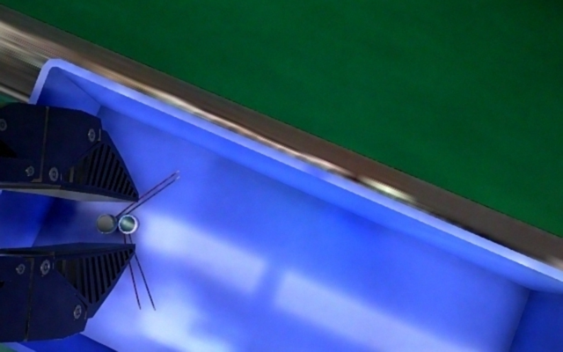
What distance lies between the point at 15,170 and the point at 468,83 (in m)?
0.212

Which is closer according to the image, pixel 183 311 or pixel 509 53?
pixel 183 311

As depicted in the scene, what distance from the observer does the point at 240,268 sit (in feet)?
0.682

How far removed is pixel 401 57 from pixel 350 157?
64 mm

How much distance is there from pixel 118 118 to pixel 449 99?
175 mm

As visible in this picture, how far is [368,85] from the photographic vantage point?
229 mm

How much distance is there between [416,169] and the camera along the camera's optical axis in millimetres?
222

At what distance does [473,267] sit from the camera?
0.204 meters

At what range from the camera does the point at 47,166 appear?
0.425 feet

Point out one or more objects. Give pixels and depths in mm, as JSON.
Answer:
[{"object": "microphone", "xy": [127, 224], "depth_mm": 208}]

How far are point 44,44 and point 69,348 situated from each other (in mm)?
158

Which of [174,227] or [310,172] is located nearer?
[310,172]

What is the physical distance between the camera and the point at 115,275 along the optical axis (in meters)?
0.177

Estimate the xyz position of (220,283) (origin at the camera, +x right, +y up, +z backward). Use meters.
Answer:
(-0.030, -0.053, -0.207)

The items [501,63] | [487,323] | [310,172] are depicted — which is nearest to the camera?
[310,172]

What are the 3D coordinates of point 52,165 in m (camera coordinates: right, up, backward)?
(-0.072, 0.003, -0.132)

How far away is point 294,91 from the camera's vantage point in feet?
0.753

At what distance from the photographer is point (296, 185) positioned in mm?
204
